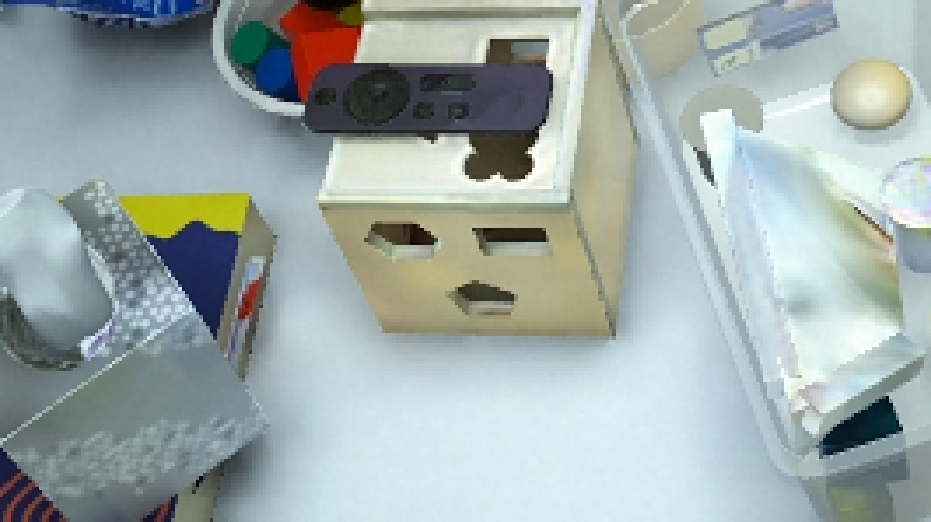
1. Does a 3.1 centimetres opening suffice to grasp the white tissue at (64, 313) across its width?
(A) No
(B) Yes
(A)
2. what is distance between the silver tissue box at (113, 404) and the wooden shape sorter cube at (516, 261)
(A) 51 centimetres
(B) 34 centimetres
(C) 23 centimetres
(C)
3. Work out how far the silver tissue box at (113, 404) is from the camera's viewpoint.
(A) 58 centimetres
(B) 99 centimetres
(B)
